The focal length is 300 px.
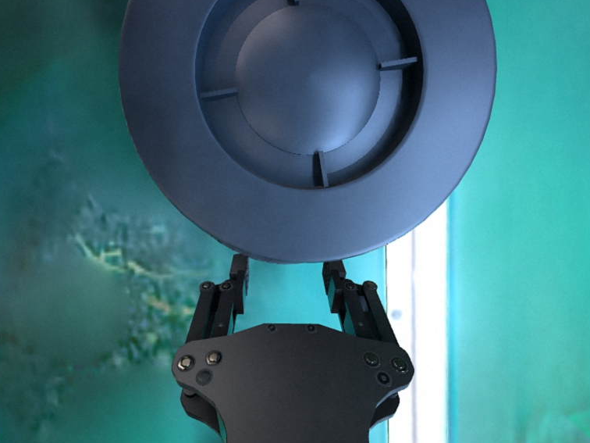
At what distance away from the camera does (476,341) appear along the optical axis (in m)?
0.249

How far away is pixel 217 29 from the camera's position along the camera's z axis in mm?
89

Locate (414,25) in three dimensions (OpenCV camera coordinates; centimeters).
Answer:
(3.4, -5.7, 8.9)

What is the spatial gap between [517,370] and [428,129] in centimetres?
26.0

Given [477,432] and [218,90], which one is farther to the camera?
[477,432]

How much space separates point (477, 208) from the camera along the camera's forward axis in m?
0.241

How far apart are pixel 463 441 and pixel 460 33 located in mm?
301

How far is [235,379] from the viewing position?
0.340ft

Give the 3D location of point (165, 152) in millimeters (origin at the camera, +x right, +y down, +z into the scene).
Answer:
(-38, -20, 84)

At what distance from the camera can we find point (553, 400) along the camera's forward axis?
257 millimetres

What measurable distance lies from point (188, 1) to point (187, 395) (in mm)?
138

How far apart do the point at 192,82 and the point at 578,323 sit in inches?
13.03

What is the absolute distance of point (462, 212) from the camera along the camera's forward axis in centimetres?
24.0

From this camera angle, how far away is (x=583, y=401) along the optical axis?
0.851 ft

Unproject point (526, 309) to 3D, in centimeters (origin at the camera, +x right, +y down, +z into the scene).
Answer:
(18.3, 7.1, 25.0)

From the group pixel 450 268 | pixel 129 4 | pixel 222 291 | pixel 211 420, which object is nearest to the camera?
pixel 129 4

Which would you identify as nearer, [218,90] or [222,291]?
[218,90]

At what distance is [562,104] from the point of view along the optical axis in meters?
0.240

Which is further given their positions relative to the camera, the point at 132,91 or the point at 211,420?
the point at 211,420

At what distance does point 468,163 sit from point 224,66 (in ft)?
0.263

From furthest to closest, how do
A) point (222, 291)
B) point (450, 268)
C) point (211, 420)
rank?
point (450, 268)
point (222, 291)
point (211, 420)

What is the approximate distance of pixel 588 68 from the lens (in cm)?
23.9

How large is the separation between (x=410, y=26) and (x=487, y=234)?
0.203m
